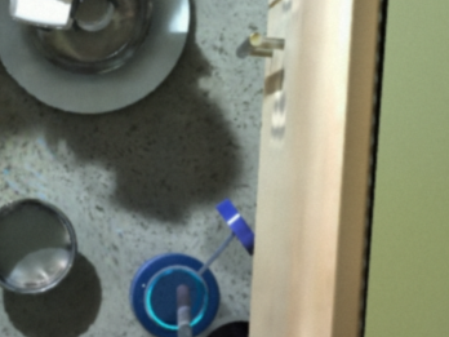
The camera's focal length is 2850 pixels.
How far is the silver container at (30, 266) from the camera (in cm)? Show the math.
Real size ≈ 10.5 cm
Edge pixels: (29, 198), (29, 295)
Apparent size = 295 − 198 = 97 px
Distance = focal length × real size ÷ apparent size = 2850 × 10.5 ÷ 97 = 308.5 cm
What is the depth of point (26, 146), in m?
3.185
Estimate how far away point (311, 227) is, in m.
2.030
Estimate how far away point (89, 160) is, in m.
3.188
